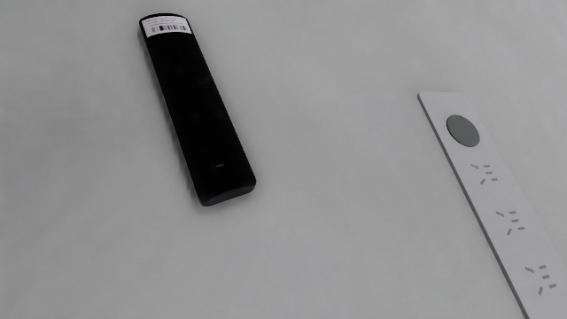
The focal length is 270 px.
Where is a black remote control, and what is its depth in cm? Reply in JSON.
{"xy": [224, 156], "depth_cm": 15.9}
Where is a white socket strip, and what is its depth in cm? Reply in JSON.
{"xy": [496, 193], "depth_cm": 21.8}
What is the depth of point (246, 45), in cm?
22.5
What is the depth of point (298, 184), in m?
0.178
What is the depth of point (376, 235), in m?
0.176
